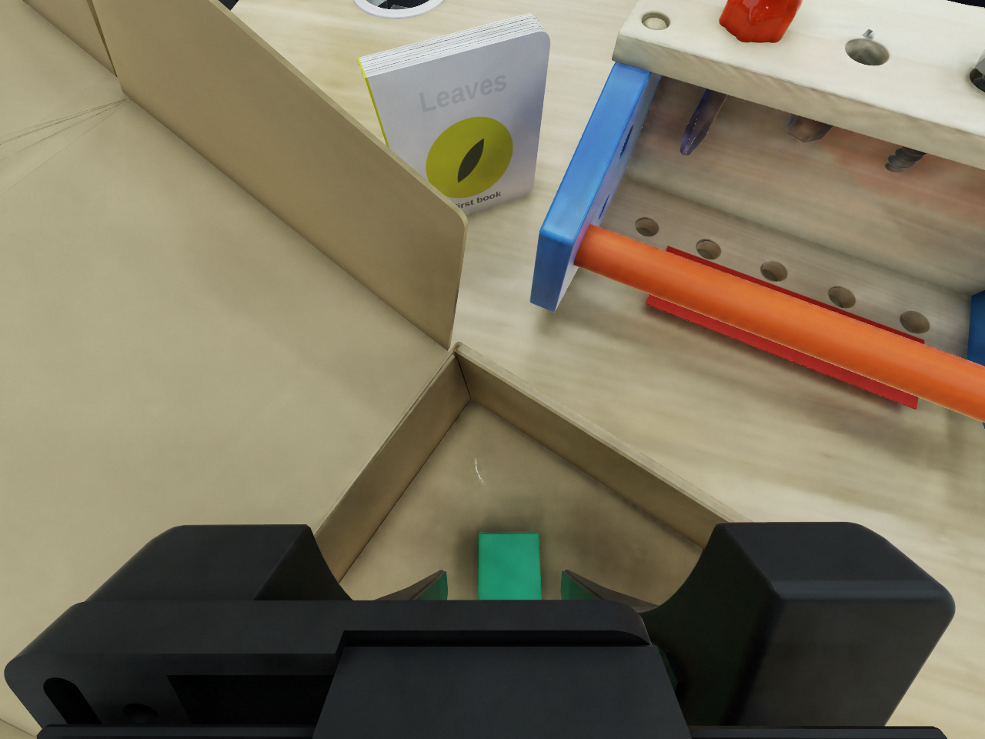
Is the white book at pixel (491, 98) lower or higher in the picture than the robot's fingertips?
Higher

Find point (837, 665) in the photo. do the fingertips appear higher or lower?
Higher

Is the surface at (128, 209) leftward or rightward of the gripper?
Left

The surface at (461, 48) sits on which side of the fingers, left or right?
Left

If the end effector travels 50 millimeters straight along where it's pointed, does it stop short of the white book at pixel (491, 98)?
Yep

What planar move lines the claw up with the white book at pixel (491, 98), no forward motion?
6 millimeters left, 186 millimeters up

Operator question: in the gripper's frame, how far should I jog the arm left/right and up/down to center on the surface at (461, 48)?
19 millimeters left, 200 millimeters up

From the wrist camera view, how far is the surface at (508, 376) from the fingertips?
Around 79 millimeters

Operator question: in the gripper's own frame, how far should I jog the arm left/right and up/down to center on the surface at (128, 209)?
126 millimeters left, 133 millimeters up

